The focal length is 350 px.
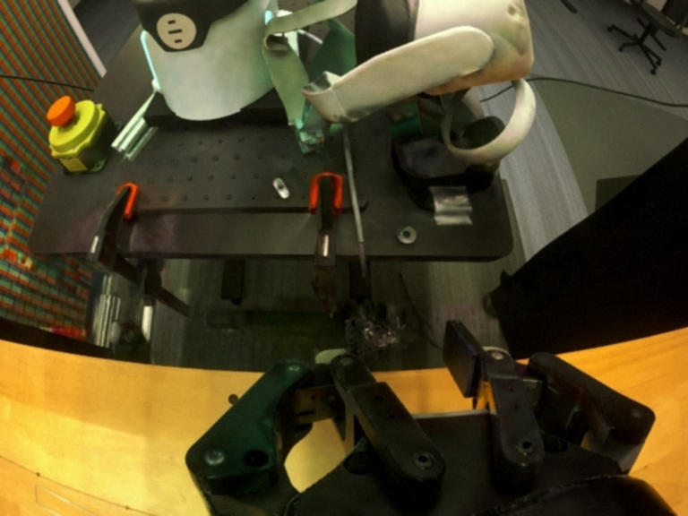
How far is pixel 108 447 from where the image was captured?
0.777 ft

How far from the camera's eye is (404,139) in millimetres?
369

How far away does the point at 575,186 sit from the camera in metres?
1.37

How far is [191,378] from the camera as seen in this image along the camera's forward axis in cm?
26.6

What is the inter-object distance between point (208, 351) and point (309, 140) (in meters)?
0.99

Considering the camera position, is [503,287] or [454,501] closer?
[454,501]

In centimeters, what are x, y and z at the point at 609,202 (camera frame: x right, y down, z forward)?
(52.2, -10.8, 53.8)

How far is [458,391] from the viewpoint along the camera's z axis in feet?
0.86

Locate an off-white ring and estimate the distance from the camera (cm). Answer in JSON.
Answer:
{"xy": [489, 150], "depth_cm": 24.2}

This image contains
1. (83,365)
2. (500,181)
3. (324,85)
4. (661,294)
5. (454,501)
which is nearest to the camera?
(454,501)

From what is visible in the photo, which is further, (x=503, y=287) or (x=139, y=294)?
(x=503, y=287)

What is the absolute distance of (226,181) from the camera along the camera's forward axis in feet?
1.12

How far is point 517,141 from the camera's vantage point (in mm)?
231

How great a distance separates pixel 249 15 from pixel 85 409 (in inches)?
15.92

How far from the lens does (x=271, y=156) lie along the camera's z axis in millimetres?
353

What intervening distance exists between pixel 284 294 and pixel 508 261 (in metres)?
0.84

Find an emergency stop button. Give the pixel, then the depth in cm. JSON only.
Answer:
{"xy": [79, 135], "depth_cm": 31.9}

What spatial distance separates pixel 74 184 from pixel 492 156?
49.2 cm

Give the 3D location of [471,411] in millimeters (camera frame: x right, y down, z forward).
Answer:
(38, 46, 93)
